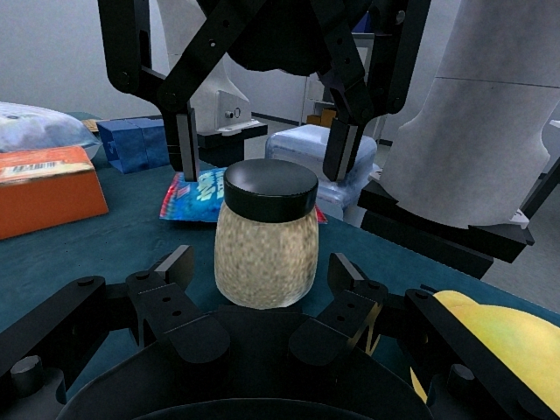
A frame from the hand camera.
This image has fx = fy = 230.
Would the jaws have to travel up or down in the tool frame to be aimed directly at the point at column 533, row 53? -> It's up.
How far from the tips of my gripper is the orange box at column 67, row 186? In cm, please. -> It measures 21.3 centimetres.
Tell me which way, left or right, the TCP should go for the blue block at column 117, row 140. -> The answer is left.
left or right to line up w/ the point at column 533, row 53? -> I'd say right.
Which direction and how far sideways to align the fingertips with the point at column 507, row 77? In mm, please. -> It comes to 212 millimetres to the right.
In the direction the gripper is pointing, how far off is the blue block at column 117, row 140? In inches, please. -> Approx. 7.9 inches.
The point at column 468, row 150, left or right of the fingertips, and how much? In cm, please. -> It's 20.5 centimetres to the right.
